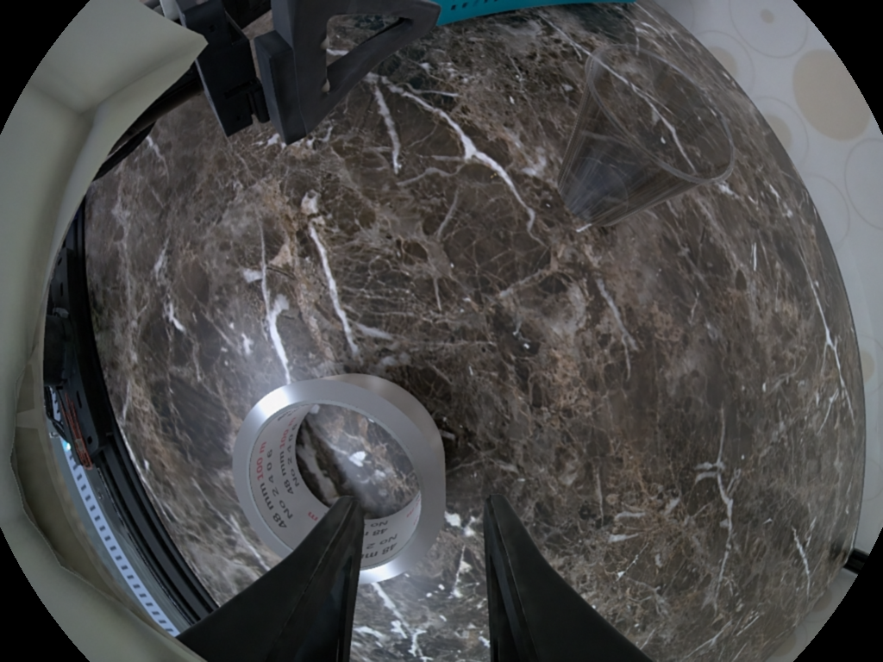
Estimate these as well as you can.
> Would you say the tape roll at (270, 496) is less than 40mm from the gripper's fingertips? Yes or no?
No
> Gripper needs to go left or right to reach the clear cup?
Right.
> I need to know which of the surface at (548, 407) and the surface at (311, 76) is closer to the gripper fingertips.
I'd say the surface at (548, 407).
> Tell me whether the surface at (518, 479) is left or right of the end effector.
Pretty sure it's right.
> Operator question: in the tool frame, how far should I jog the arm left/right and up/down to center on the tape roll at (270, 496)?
You'd move 75mm left and 36mm down.
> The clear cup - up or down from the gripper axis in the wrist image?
Head up to aim at the clear cup.
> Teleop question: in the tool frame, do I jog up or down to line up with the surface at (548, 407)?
Move down.
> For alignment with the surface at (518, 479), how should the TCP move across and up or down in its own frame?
The gripper should go 49mm right and 53mm down.
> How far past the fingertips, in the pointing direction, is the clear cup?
55mm or so.
